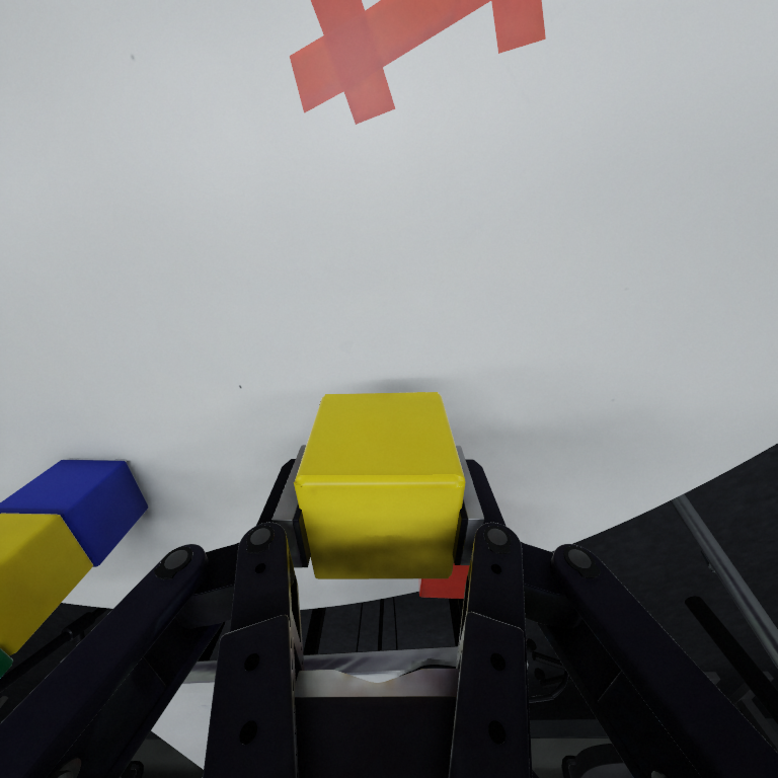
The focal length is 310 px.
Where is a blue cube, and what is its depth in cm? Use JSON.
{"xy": [95, 506], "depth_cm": 20.4}
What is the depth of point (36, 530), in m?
0.171
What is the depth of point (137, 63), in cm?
12.9
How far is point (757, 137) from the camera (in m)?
0.137
